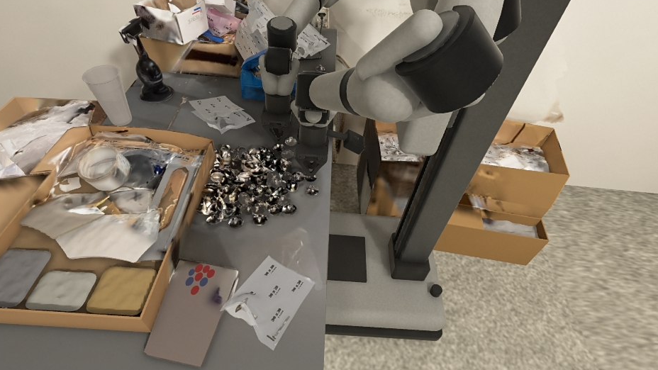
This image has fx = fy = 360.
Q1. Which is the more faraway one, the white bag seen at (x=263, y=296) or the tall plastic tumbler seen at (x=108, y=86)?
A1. The tall plastic tumbler.

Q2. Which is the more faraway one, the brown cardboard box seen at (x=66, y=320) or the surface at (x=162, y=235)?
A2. The surface at (x=162, y=235).

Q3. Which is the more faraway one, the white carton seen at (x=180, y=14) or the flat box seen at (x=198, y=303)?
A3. The white carton.

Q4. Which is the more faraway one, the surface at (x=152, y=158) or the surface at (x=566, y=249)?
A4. The surface at (x=566, y=249).

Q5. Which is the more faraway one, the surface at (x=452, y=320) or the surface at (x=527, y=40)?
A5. The surface at (x=452, y=320).

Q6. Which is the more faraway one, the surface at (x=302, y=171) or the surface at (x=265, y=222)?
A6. The surface at (x=302, y=171).

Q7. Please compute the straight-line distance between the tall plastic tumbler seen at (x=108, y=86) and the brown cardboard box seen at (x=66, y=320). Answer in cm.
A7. 52.4 centimetres.

